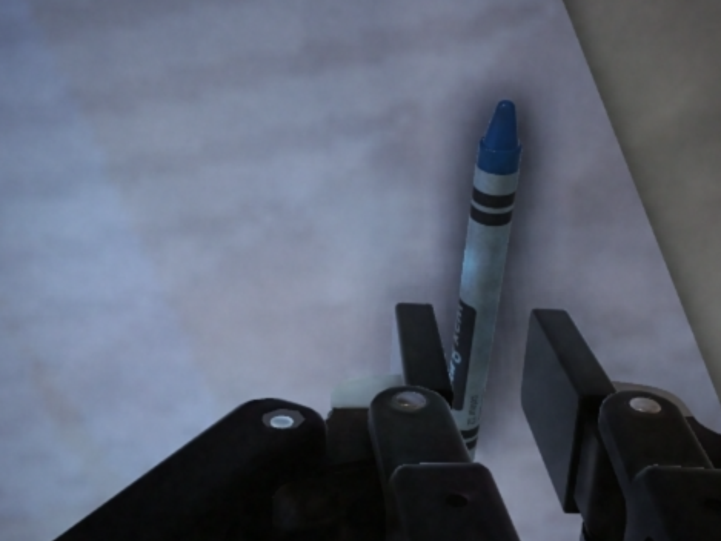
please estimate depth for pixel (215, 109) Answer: About 16.3 centimetres.
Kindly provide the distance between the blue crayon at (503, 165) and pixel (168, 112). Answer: About 6.2 centimetres.
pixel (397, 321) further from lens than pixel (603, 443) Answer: Yes.
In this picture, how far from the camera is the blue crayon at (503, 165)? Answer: About 16.1 centimetres.
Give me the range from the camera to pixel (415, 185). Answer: About 17.1 centimetres.
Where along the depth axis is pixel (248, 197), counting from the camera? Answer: About 17.3 centimetres.
